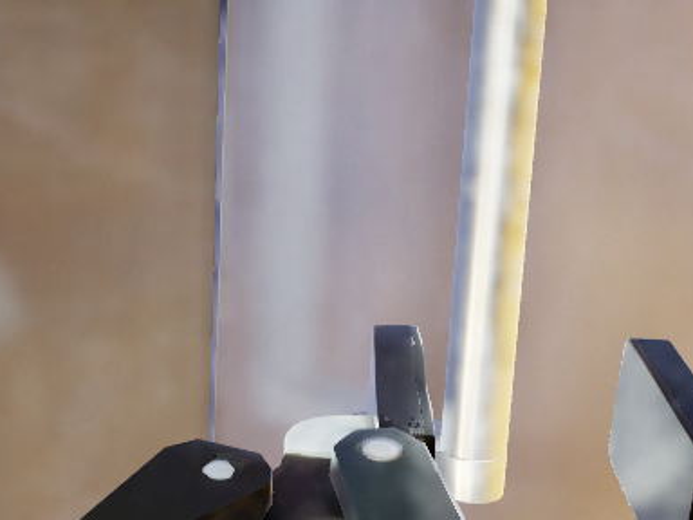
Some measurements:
The distance from the surface at (x=351, y=463) to the surface at (x=652, y=253) is 19.2 centimeters.
As far as I can tell, the surface at (x=175, y=56) is 18.3 centimeters from the camera.
Of the surface at (x=351, y=463) and the surface at (x=542, y=244), the one with the larger depth is the surface at (x=542, y=244).
